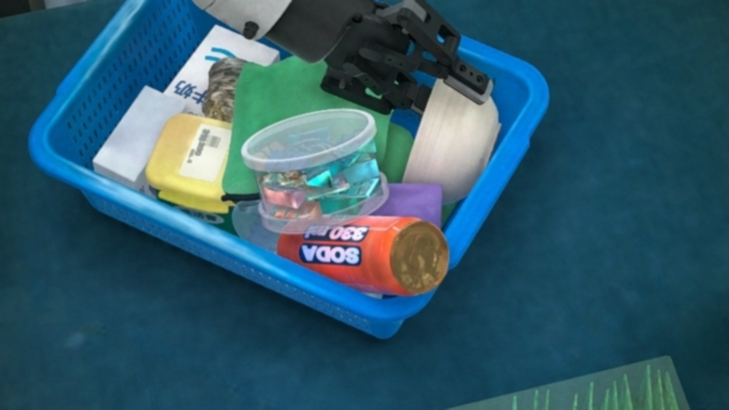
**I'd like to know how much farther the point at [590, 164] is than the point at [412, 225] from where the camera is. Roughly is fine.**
0.2 m.

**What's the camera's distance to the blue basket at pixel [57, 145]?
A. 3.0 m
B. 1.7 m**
B

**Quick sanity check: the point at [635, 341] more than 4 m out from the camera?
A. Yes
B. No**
B

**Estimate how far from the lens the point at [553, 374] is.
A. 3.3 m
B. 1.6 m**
B

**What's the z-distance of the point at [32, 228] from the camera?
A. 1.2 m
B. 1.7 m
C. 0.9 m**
B

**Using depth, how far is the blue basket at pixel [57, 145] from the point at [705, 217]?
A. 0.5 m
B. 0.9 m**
A

